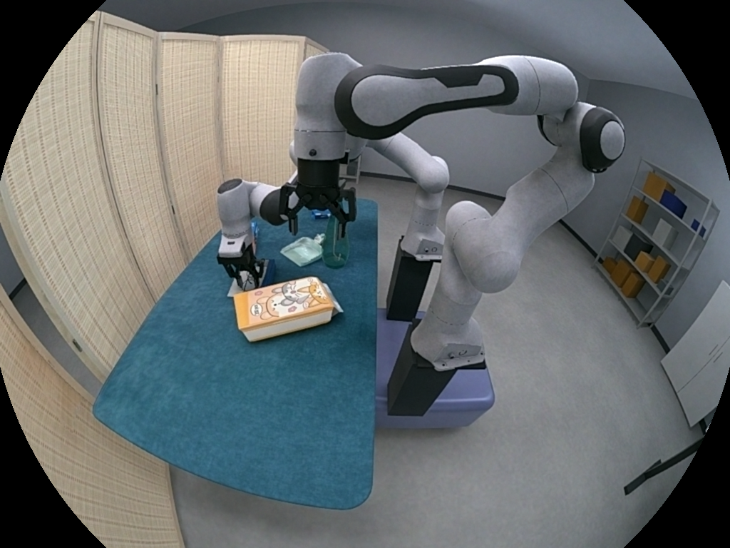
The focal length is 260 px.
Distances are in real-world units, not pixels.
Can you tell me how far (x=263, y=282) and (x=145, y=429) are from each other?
559 mm

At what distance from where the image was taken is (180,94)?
0.79 m

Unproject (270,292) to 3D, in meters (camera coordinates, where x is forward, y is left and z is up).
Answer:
(0.691, 0.263, -0.051)

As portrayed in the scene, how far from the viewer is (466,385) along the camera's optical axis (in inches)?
39.54

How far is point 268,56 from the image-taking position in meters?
1.02

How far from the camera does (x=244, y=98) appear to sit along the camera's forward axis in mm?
1111

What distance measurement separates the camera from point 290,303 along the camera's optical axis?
2.183 ft

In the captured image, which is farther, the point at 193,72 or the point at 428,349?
the point at 193,72

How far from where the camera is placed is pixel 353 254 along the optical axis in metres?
1.01

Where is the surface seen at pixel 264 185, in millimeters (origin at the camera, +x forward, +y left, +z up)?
(648, 275, 243)

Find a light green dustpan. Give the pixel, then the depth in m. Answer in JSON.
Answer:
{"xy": [298, 252], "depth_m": 0.981}

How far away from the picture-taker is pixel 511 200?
16.20 inches

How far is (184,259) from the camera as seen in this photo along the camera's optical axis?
117.3 cm

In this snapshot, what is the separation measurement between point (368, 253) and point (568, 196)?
0.76m

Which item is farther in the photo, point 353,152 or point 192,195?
point 192,195

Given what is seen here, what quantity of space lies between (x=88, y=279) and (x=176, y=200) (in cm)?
73.0

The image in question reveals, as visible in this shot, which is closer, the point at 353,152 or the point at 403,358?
the point at 403,358

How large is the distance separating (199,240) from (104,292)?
835 millimetres
